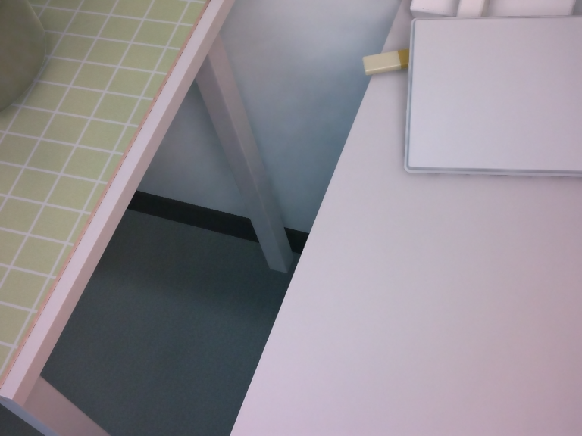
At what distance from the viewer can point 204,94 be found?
119.6cm

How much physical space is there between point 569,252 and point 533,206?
0.190 feet

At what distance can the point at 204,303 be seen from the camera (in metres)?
1.64

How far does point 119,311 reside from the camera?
65.57 inches

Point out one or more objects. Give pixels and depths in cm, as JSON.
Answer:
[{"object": "cream yellow block", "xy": [395, 57], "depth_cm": 89.3}]

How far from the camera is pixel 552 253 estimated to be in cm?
75.1

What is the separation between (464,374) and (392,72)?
0.35m

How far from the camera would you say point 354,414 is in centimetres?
70.3

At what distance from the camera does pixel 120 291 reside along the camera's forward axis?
5.546 ft

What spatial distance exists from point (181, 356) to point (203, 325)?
0.07 metres

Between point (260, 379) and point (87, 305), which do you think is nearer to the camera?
point (260, 379)

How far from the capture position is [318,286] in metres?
0.77

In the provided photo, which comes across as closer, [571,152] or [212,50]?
[571,152]

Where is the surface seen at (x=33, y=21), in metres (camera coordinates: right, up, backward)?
(-0.304, 0.232, -0.968)

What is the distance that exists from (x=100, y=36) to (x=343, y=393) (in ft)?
1.81

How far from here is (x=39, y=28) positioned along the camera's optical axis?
0.99m

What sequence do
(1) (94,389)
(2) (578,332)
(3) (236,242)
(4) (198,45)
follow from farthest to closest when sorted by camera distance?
1. (3) (236,242)
2. (1) (94,389)
3. (4) (198,45)
4. (2) (578,332)

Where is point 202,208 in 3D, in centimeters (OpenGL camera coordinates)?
(-17.9, 1.9, -166.7)
